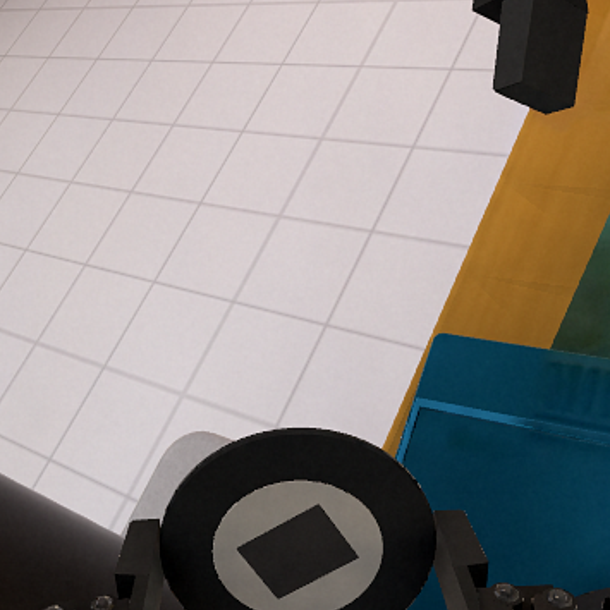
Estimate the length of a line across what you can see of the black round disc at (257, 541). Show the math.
Real size: about 6.6 cm
Endpoints: (159, 541), (436, 541)
Apparent size = 436 - 159 = 277 px
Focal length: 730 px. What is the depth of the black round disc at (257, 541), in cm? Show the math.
Distance = focal length * real size / apparent size = 730 * 6.6 / 277 = 17.4 cm
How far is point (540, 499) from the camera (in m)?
0.260
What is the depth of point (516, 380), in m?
0.285
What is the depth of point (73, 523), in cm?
42.5
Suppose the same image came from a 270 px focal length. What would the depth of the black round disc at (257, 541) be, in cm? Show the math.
Distance = focal length * real size / apparent size = 270 * 6.6 / 277 = 6.4 cm
